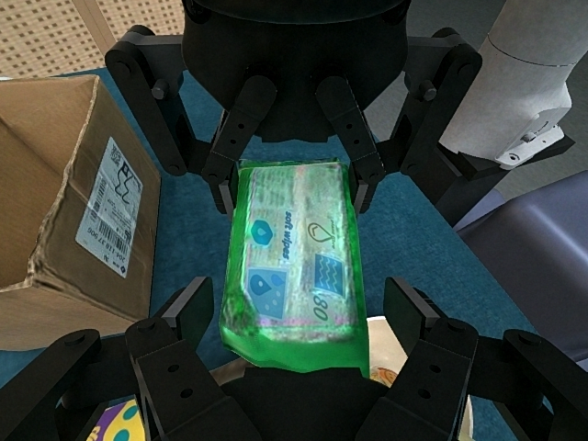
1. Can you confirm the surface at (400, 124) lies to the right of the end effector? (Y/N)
Y
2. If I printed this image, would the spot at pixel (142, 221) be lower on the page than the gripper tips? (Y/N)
N
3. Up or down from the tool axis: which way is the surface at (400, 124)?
up
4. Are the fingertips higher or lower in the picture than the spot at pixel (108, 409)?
higher
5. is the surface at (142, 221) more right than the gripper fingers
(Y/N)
N
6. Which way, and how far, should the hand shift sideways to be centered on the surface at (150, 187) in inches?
left: 8.0
